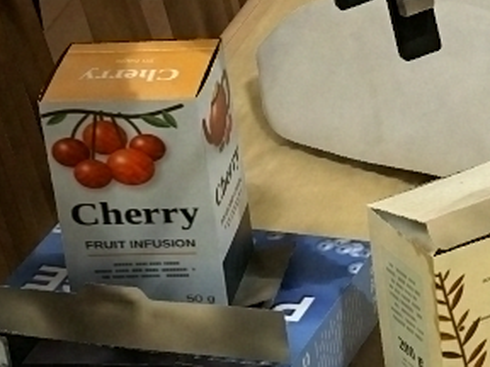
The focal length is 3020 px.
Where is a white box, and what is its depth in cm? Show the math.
Position in the image: (135, 203)
Endpoints: (54, 192), (241, 160)
Size in pixels = √((241 - 54)² + (192 - 160)²) = 190 px
True size ≈ 10.6 cm
Depth = focal length · true size / size in pixels = 3020 · 10.6 / 190 = 168.5 cm
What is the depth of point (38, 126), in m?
2.101
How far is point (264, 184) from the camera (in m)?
1.857
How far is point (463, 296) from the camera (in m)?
1.563
